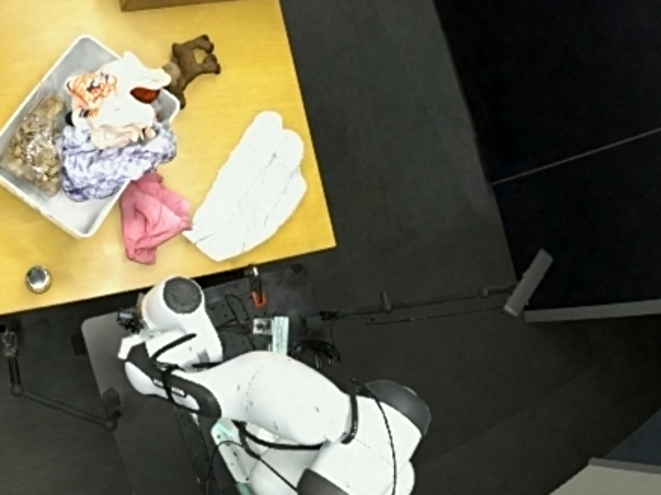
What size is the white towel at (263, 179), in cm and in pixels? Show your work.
Physical span ~ 39.9 cm
Opposite edges: (212, 259), (294, 132)
Span in pixels = sqrt((294 - 212)**2 + (259 - 132)**2) = 151 px
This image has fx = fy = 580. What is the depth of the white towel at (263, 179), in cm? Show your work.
Distance = focal length * physical span / span in pixels = 580 * 39.9 / 151 = 153.3 cm
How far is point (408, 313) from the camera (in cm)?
250.4
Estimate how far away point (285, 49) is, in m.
1.649
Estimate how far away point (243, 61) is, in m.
1.578
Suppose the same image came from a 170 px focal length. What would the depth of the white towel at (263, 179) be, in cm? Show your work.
Distance = focal length * physical span / span in pixels = 170 * 39.9 / 151 = 44.9 cm
